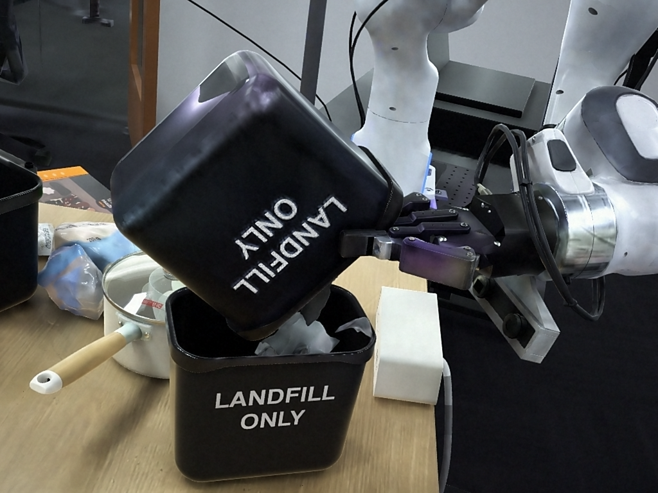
Q: What depth would a depth sensor at the camera report for the black landfill bin located at (273, 163)?
A: approximately 57.5 centimeters
Q: does the spot at pixel (603, 200) sit closer to the lens than the white pot located at (147, 346) does
Write 1 for yes and 0 for no.
A: 1
Q: Estimate the distance that separates the white box located at (411, 318) and the spot at pixel (272, 115).
A: approximately 47.1 centimeters
Q: I'm checking: the white box located at (411, 318) further than 60 centimeters from the camera? Write 1 for yes and 0 for no.
A: 1
Q: What is the direct line distance between the black landfill bin located at (273, 163) and the white pot located at (147, 346)?
A: approximately 36.7 centimeters
Q: Checking: how far is the spot at pixel (410, 48) from my camera right now?
A: approximately 122.3 centimeters
Q: Tell me the distance from the viewpoint to the spot at pixel (455, 334).
A: approximately 242.6 centimeters
